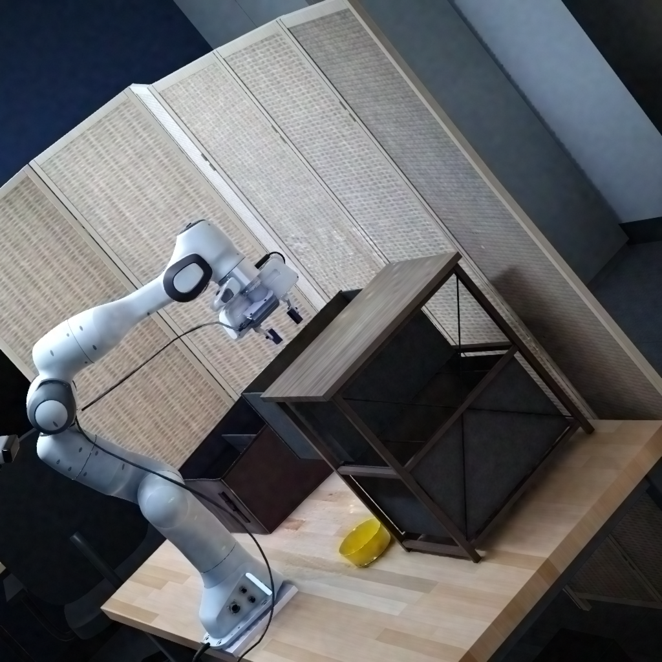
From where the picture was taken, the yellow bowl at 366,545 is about three hundred sixty-four centimetres away.
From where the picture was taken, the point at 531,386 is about three hundred forty-one centimetres away.
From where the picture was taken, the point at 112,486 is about three hundred seventy-two centimetres away.
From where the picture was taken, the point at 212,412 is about four hundred eighty-nine centimetres away.
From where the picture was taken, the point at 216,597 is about three hundred seventy-nine centimetres away.
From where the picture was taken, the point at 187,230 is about three hundred sixty-two centimetres away.
